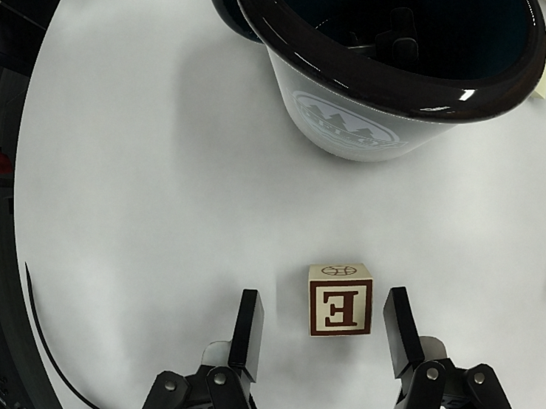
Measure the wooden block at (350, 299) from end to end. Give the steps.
True size ≈ 2.9 cm
Edges: (308, 300), (373, 299)
Apparent size = √((373 - 308)² + (300 - 299)²) = 65 px
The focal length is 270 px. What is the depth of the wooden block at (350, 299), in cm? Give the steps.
Distance from the camera = focal length · true size / apparent size = 270 · 2.9 / 65 = 12.0 cm
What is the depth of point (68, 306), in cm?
14.7
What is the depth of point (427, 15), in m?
0.110
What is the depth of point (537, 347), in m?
0.142
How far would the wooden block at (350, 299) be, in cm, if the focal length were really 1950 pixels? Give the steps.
Distance from the camera = focal length · true size / apparent size = 1950 · 2.9 / 65 = 87.0 cm
